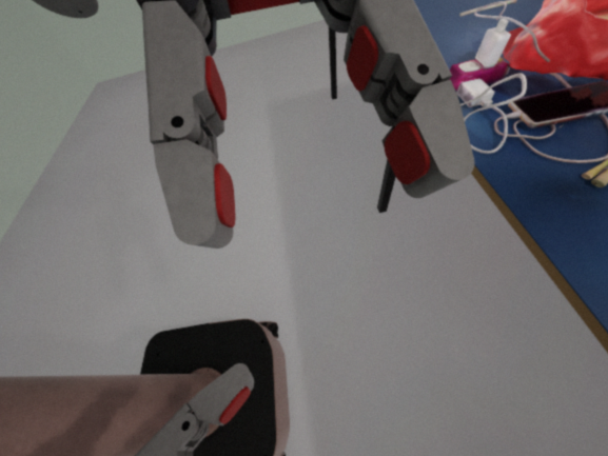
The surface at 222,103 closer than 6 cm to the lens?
no
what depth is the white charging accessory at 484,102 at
47.9 cm
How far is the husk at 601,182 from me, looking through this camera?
36.1 cm
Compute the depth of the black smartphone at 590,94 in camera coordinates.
45.1 cm
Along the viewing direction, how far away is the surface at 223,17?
15.8 cm
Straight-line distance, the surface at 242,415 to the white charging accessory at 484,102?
101.8 cm
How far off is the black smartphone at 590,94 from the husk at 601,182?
21.5 cm
